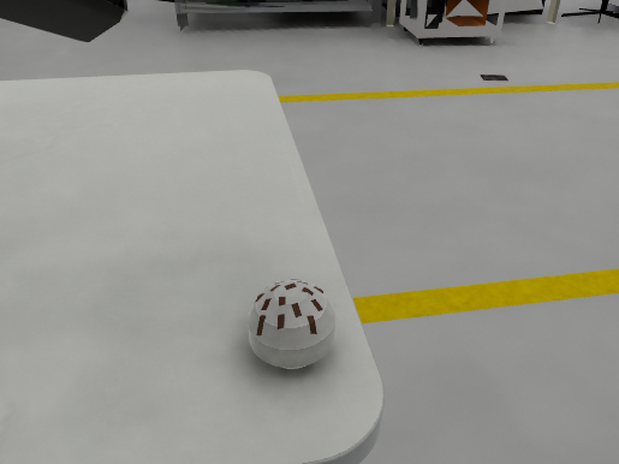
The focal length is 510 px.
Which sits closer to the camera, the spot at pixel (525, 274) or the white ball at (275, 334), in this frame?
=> the white ball at (275, 334)
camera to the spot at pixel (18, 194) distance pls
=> 17.4 inches
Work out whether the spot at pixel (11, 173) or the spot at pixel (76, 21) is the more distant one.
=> the spot at pixel (11, 173)
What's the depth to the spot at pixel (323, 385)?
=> 10.7 inches
